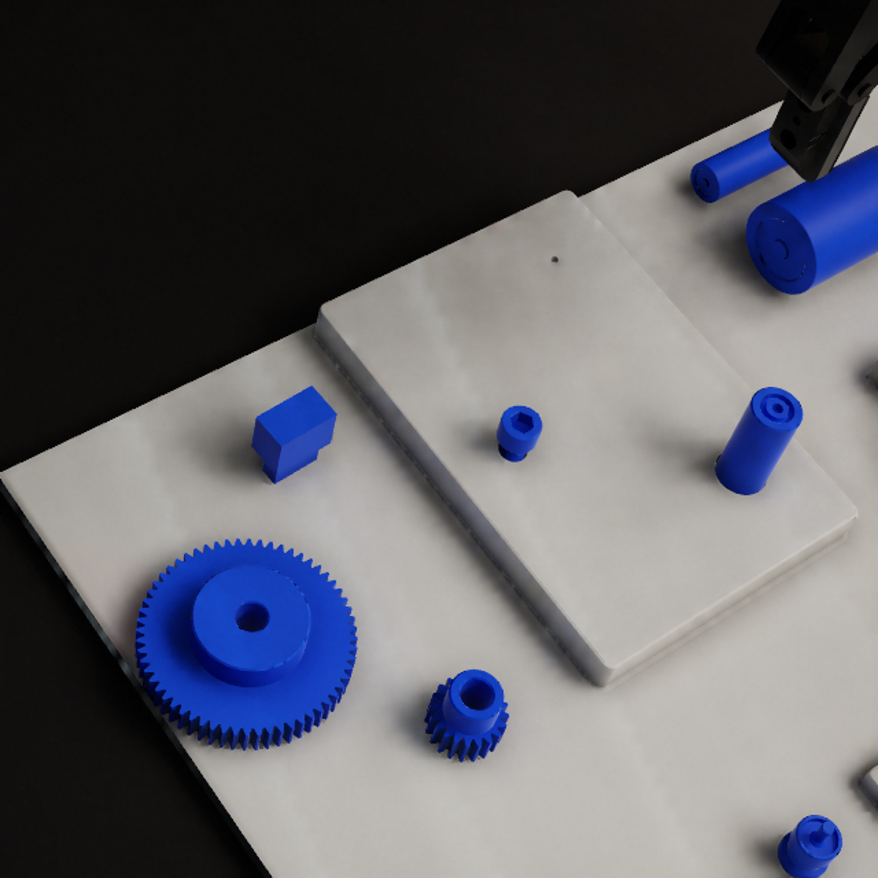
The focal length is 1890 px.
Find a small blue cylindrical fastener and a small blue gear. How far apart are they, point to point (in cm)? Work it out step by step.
Small blue cylindrical fastener: pixel (513, 443), depth ≈ 56.9 cm
Small blue gear: pixel (468, 714), depth ≈ 52.2 cm
Offset in the image plane ≈ 7.6 cm
Depth offset = 56.9 - 52.2 = 4.7 cm
Distance = sqrt(offset in the image plane^2 + depth offset^2) = sqrt(7.6^2 + 4.7^2) = 8.9 cm
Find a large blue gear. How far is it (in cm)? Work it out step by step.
Pixel: (233, 677)
Edges: (138, 617), (352, 671)
Size in the image = sqrt((352 - 138)^2 + (671 - 617)^2) = 221 px
Actual size ≈ 6.2 cm
Depth = focal length * actual size / size in the image = 1890 * 6.2 / 221 = 53.0 cm
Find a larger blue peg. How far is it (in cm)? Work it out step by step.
Pixel: (777, 410)
Edges: (735, 427), (782, 454)
Size in the image = sqrt((782 - 735)^2 + (454 - 427)^2) = 54 px
Actual size ≈ 1.6 cm
Depth = focal length * actual size / size in the image = 1890 * 1.6 / 54 = 56.0 cm
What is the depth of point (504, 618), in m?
0.565
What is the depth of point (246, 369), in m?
0.598
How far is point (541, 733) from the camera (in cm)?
54.6
